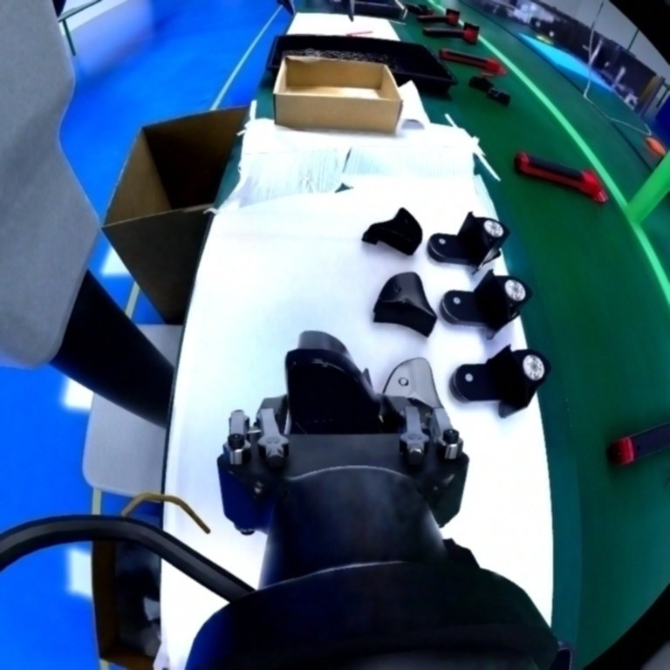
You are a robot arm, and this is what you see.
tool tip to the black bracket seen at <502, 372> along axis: 9.0 cm.
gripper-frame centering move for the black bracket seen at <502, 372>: Right by 18.0 cm / down by 1.0 cm.
